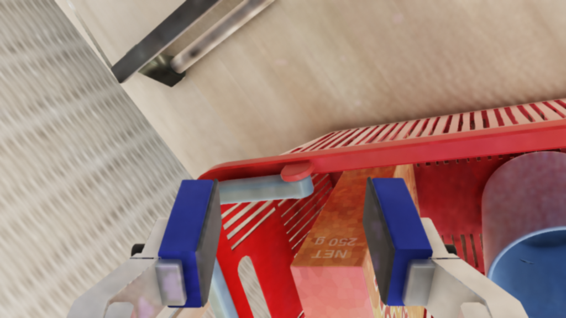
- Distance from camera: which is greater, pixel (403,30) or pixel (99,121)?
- Farther: pixel (99,121)
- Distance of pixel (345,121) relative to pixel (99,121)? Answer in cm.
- ~28.4 cm
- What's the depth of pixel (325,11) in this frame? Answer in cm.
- Somewhere near 32.1 cm.
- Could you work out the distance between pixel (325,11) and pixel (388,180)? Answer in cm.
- Estimated: 21.0 cm.
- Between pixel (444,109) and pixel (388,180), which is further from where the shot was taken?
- Looks like pixel (444,109).
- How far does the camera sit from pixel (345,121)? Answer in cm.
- Approximately 34.9 cm.
